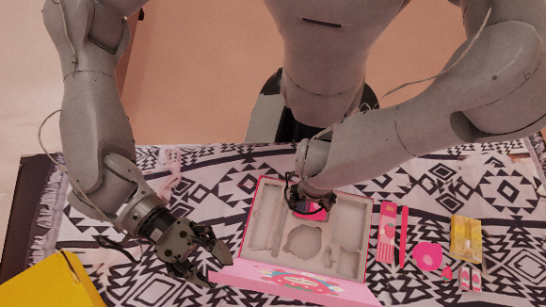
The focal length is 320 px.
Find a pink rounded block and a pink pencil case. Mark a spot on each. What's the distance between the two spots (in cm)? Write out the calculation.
Pink rounded block: pixel (426, 255), depth ~ 84.6 cm
Pink pencil case: pixel (388, 215), depth ~ 89.2 cm
Offset in the image plane ~ 13.7 cm
Depth offset = 89.2 - 84.6 = 4.6 cm
Distance = sqrt(offset in the image plane**2 + depth offset**2) = sqrt(13.7**2 + 4.6**2) = 14.5 cm
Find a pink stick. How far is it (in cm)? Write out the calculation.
Pixel: (404, 219)
Edges: (401, 268), (405, 206)
Span in pixels = sqrt((405 - 401)**2 + (268 - 206)**2) = 62 px
Real span ~ 17.5 cm
Depth = focal length * real span / span in pixels = 320 * 17.5 / 62 = 90.3 cm
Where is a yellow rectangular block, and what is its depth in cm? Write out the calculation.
Pixel: (463, 232)
Edges: (465, 216), (465, 260)
Span in pixels = 260 - 216 = 44 px
Real span ~ 12.4 cm
Depth = focal length * real span / span in pixels = 320 * 12.4 / 44 = 90.2 cm
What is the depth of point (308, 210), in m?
0.837
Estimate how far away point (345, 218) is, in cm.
85.8
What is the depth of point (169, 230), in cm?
52.7
